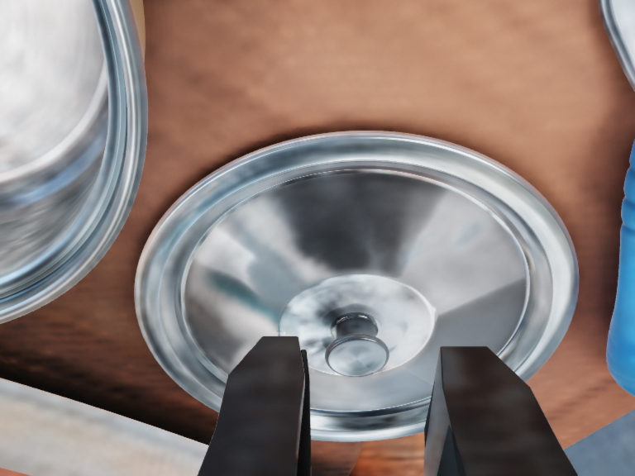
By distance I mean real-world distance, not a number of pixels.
| point x=188, y=415 distance from point x=105, y=94 | 9.9 centimeters |
| depth to point x=105, y=94 | 10.1 centimeters |
| additional distance point x=390, y=419 beyond point x=121, y=180 | 8.4 centimeters |
| range delta point x=83, y=376 minus point x=408, y=106 | 5.0 centimeters |
| depth to point x=188, y=415 | 16.6 centimeters |
